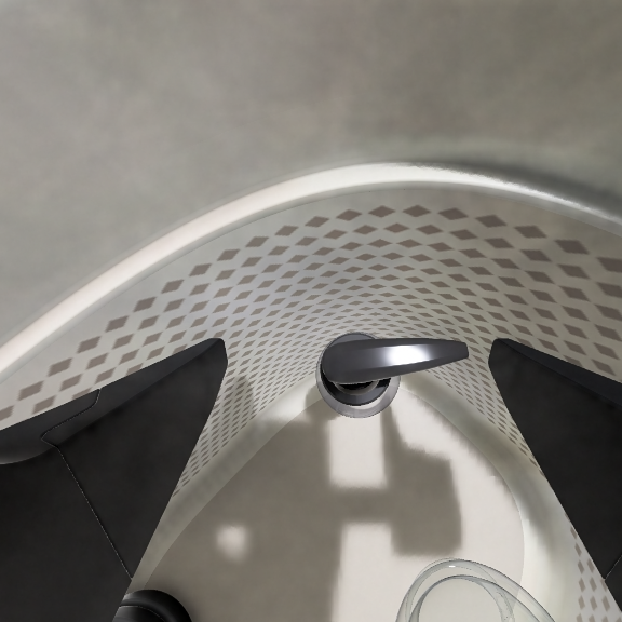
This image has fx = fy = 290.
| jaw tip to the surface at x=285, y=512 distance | 17.1cm |
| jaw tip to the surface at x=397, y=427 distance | 14.0cm |
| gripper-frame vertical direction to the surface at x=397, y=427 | down |
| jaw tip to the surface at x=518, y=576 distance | 20.2cm |
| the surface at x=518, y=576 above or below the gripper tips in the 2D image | below |
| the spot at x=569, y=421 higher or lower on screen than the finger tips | lower |
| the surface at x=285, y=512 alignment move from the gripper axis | left 4.4cm and down 15.8cm |
